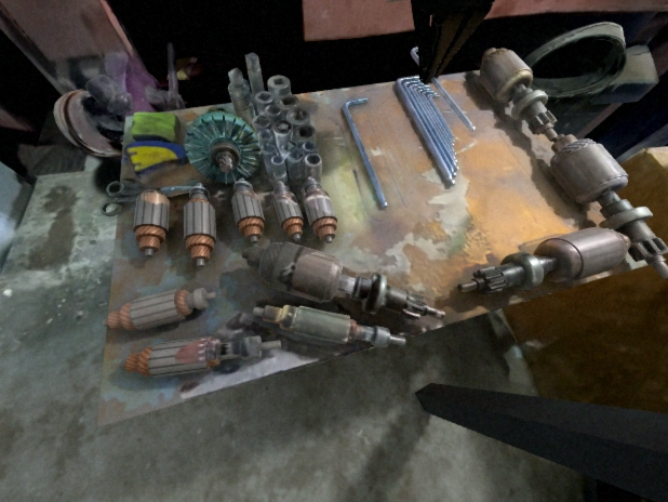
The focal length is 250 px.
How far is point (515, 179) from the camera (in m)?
0.348
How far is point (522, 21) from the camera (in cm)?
104.3
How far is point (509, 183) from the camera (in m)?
0.345
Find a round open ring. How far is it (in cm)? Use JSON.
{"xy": [592, 44], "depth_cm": 55.8}
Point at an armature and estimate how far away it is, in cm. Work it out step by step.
Location: (560, 265)
Endpoints: (457, 288), (630, 241)
Apparent span = √((630 − 457)² + (288 − 241)²) = 179 px
True span ≈ 18.6 cm
Distance = focal length × true span ÷ apparent span = 250 × 18.6 ÷ 179 = 26.0 cm
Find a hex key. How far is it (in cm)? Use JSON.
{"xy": [427, 137], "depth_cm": 36.4}
